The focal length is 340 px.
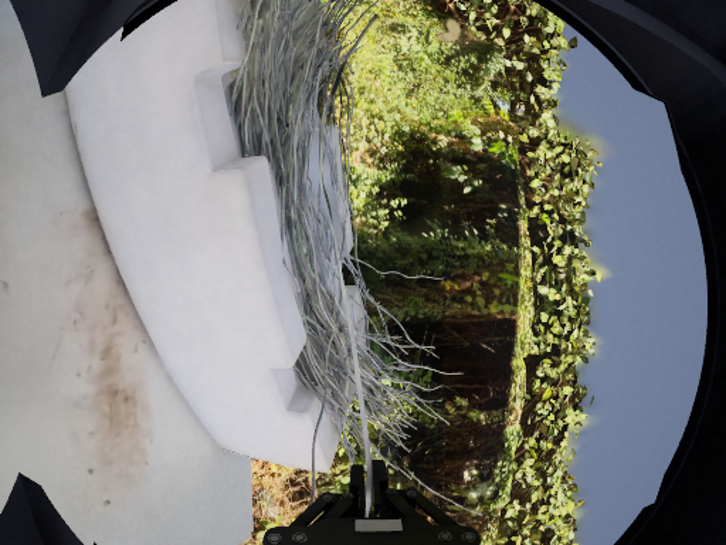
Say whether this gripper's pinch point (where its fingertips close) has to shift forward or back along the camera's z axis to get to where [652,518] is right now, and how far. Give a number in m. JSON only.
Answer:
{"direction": "back", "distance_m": 0.167}

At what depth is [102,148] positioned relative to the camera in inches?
9.39

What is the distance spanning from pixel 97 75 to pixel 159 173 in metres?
0.125

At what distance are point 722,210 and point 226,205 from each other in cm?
27.9

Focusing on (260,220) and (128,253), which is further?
(128,253)

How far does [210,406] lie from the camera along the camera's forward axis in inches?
16.05

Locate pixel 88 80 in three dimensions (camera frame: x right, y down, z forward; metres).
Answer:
(-0.258, -0.181, 0.204)

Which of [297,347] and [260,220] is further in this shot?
[297,347]

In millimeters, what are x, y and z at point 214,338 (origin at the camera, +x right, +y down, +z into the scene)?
(-159, 71, 332)

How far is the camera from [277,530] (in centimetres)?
10.9

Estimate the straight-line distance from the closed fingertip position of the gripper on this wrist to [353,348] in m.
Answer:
0.074

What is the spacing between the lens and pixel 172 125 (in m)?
0.223

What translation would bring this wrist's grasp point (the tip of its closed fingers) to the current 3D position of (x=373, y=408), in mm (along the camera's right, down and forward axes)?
(13, 87, 300)

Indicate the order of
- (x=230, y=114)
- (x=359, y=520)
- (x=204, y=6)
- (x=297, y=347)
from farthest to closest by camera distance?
(x=297, y=347) > (x=230, y=114) > (x=204, y=6) > (x=359, y=520)

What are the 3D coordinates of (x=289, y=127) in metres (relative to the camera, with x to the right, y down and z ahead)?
(-0.082, -0.164, 0.349)

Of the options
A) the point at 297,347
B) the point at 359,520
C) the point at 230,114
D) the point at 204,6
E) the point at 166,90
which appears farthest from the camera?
the point at 297,347

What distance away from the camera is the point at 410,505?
0.132 metres

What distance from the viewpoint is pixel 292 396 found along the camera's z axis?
395 mm

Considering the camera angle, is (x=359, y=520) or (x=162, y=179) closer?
(x=359, y=520)

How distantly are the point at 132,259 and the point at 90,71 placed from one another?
0.200 meters

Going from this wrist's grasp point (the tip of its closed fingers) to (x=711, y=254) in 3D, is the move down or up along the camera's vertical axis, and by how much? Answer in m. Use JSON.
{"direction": "up", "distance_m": 0.116}

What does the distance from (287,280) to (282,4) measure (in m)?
0.272

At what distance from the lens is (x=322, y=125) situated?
194 mm

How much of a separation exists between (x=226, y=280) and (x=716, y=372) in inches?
12.44

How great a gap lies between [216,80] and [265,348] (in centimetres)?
25.7

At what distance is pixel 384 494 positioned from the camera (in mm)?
142

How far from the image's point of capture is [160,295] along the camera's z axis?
0.316 metres
